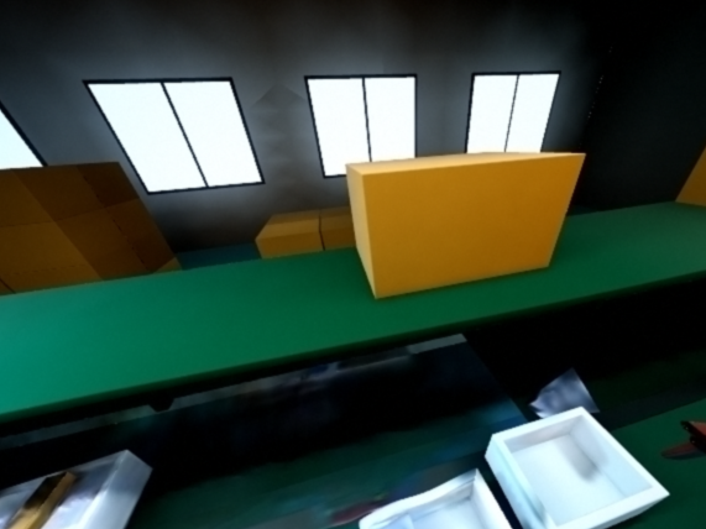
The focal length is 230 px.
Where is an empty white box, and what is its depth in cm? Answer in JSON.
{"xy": [549, 457], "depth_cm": 60.0}
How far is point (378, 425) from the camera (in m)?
0.712
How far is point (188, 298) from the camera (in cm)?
51.3
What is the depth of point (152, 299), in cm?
51.8
